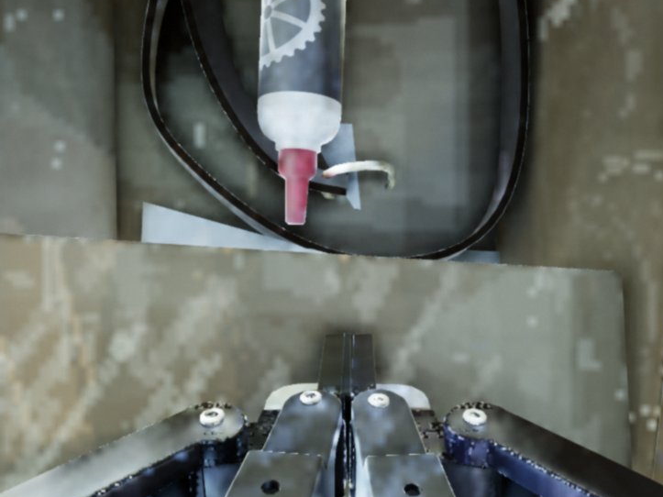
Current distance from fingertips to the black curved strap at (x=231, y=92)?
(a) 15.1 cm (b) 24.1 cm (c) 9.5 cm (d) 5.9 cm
(a)
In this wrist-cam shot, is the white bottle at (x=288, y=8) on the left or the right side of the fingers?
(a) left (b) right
(a)
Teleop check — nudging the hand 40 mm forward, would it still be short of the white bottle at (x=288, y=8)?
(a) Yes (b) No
(a)
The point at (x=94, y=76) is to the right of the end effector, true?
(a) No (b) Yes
(a)
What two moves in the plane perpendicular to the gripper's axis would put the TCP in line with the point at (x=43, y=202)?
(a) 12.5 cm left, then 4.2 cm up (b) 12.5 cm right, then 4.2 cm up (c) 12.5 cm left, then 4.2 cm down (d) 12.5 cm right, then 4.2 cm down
(a)
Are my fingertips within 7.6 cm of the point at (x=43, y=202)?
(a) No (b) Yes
(a)
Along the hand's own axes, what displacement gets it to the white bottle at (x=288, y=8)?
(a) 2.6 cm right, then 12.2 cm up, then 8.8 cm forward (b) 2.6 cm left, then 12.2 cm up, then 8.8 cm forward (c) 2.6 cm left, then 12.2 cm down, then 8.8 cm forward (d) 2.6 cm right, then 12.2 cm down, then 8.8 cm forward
(b)
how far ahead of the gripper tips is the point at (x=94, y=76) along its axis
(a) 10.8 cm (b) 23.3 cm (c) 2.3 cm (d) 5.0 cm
(a)
